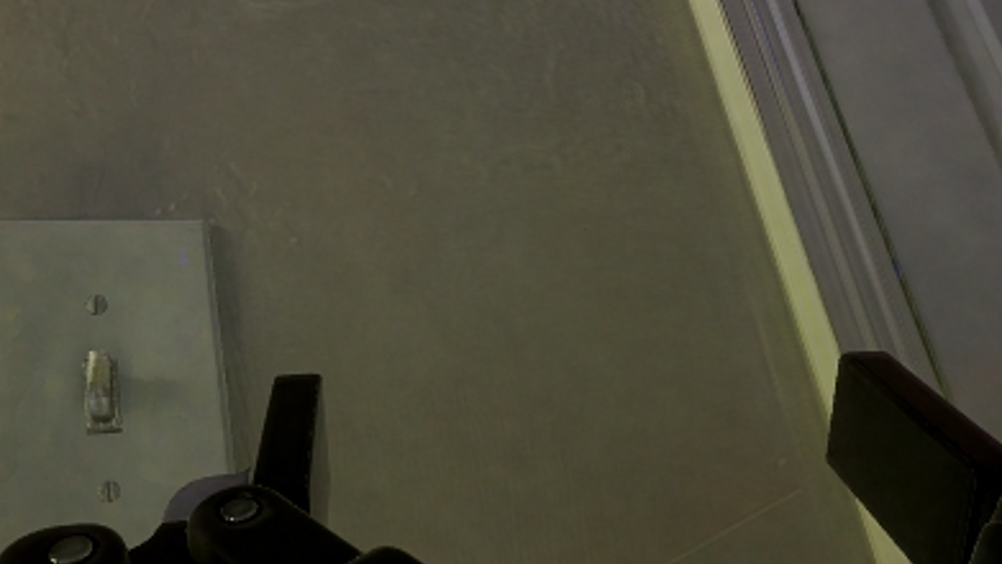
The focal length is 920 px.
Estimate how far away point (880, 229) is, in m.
0.453
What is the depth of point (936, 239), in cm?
46.2
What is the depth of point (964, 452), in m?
0.120
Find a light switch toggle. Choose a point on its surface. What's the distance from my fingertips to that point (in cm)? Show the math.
Where the fingertips would meet: at (563, 380), depth ≈ 16.8 cm
Light switch toggle: at (96, 373), depth ≈ 28.7 cm
Ahead = object depth - fingertip depth = 28.7 - 16.8 = 11.9 cm
Right of the fingertips ≈ -12.4 cm
Down from the fingertips ≈ 1.3 cm
Distance = √(ahead² + right² + down²) = √(11.9² + (-12.4)² + 1.3²) = 17.2 cm
